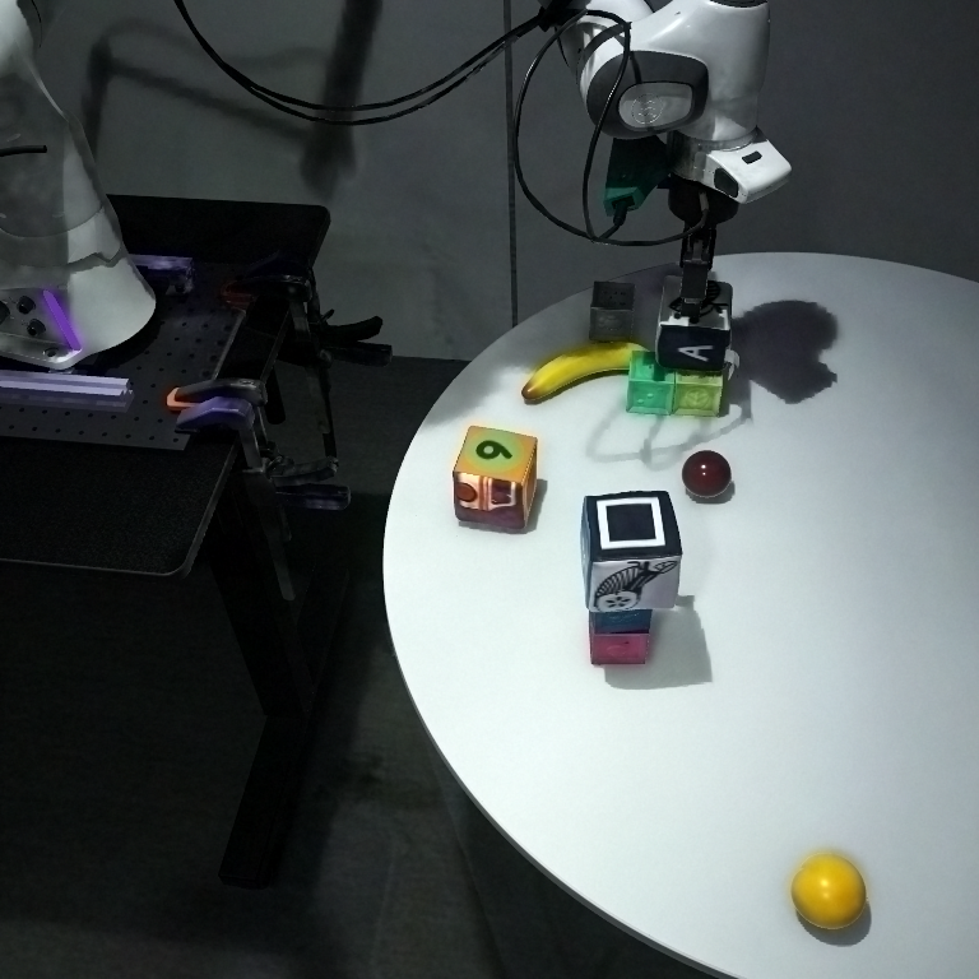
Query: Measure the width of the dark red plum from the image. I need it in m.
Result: Something like 0.05 m.
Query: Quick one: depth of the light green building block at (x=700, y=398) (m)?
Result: It's about 1.31 m away.
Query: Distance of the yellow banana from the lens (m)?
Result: Somewhere near 1.34 m.
